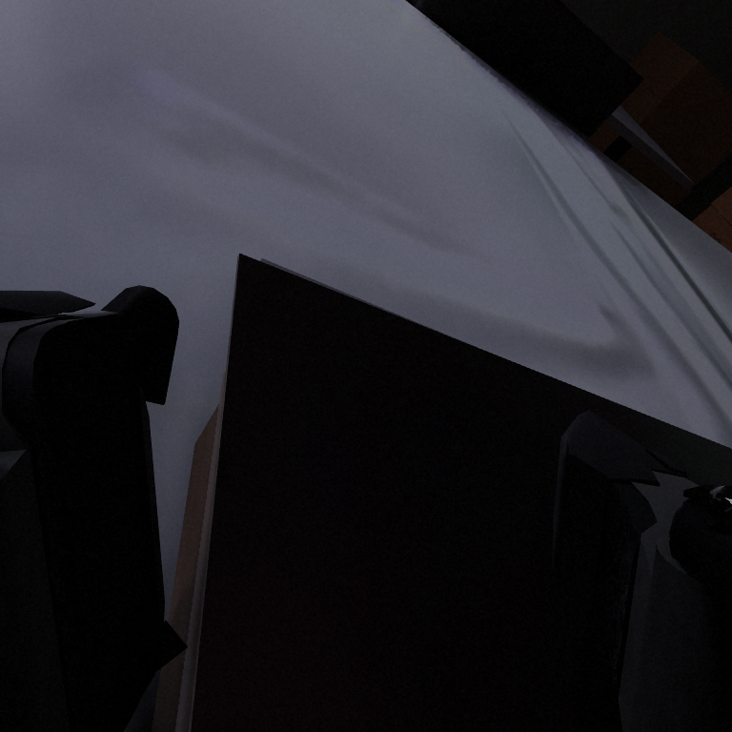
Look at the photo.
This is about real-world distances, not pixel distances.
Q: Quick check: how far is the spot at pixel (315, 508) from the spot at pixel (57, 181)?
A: 13.6 cm
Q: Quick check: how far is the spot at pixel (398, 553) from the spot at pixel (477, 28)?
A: 88.0 cm
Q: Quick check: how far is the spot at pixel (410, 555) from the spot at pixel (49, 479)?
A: 6.3 cm
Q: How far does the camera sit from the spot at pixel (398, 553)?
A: 9.3 cm
